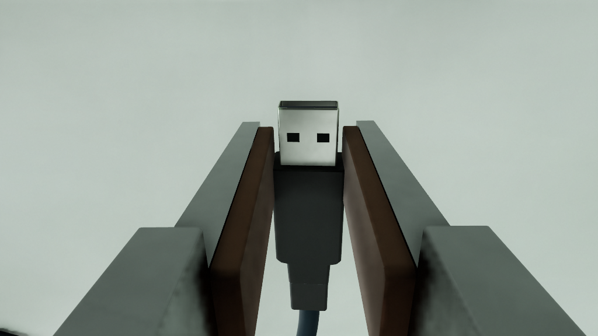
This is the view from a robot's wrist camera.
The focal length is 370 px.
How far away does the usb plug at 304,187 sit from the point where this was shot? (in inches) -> That's 3.0 inches.
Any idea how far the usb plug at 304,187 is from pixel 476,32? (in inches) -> approx 3.7 inches
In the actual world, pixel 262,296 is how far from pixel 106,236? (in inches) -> I'd say 3.7 inches.
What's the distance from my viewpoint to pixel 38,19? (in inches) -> Close to 5.1 inches.
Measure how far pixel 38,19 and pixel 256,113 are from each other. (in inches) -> Close to 3.2 inches.
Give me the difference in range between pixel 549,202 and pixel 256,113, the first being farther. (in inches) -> My estimate is 0.9 inches.
